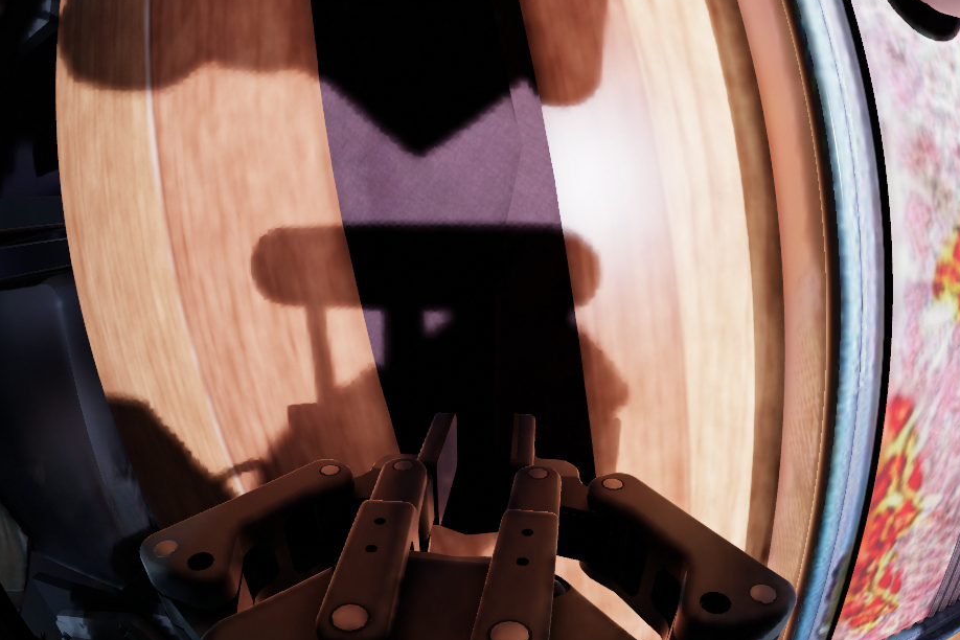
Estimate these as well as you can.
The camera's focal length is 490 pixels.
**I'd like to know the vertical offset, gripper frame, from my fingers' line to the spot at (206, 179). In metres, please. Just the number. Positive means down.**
-0.098

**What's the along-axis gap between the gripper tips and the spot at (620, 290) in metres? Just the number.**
0.029

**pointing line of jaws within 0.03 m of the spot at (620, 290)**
No

